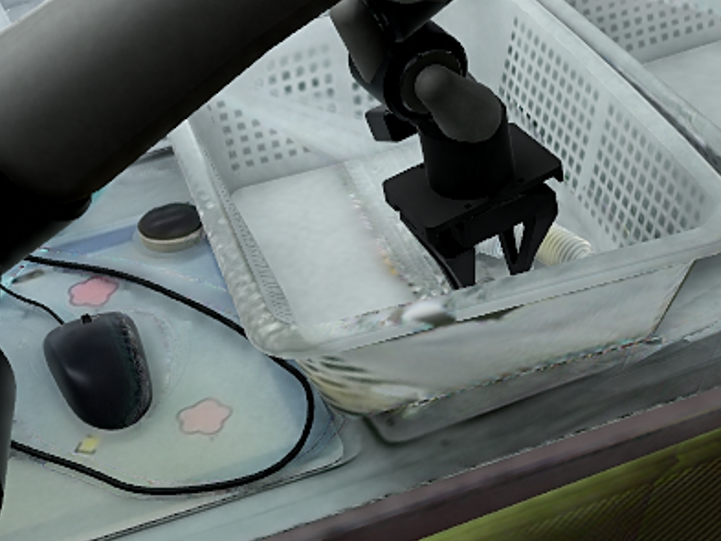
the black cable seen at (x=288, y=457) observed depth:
1079mm.
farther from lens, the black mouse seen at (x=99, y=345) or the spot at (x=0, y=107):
The black mouse seen at (x=99, y=345).
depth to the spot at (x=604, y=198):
1227mm.
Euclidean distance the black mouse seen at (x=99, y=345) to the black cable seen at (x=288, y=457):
158mm.
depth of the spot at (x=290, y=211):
1309mm.
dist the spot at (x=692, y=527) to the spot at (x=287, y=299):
325mm.
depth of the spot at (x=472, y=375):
1121mm.
